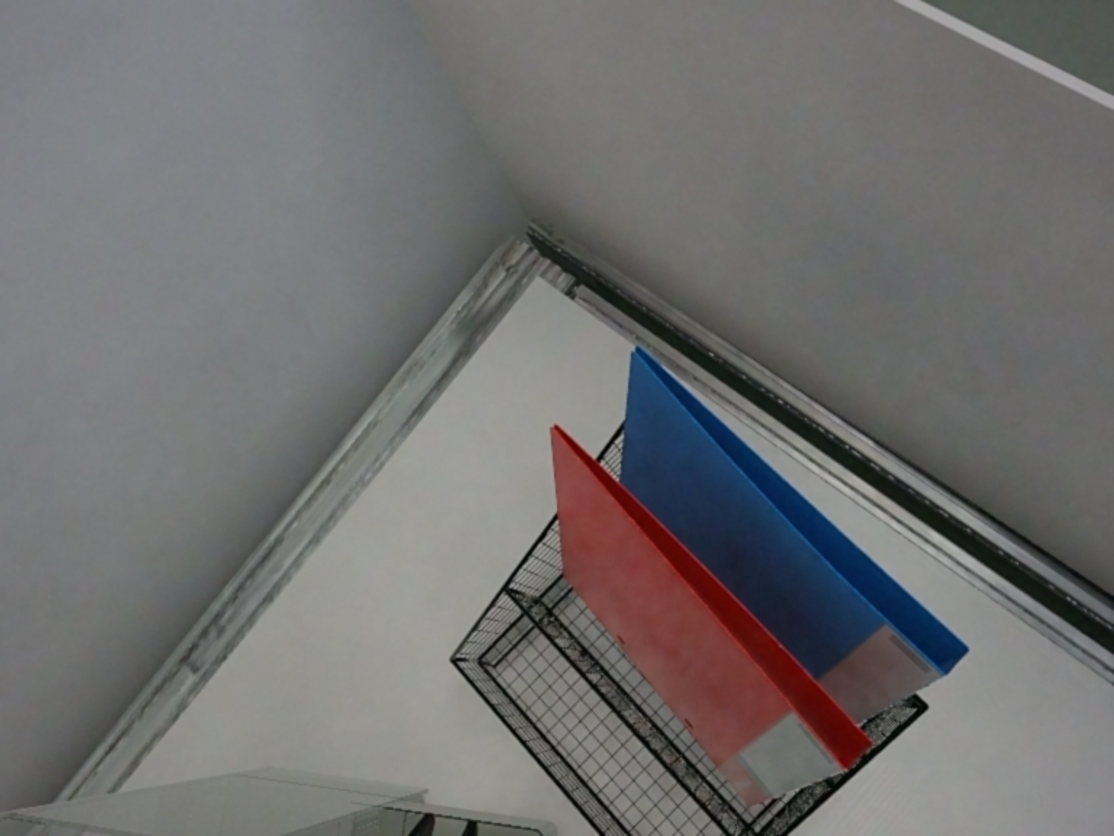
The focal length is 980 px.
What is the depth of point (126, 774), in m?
0.964
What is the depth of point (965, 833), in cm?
76.7
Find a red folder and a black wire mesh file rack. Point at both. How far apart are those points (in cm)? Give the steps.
Red folder: at (696, 671), depth ≈ 62.5 cm
Black wire mesh file rack: at (913, 704), depth ≈ 62.3 cm
Gap across the image ≈ 13.8 cm
Depth gap = 62.5 − 62.3 = 0.2 cm
Distance = √(gap across the image² + depth gap²) = √(13.8² + 0.2²) = 13.8 cm
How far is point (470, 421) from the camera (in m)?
0.943
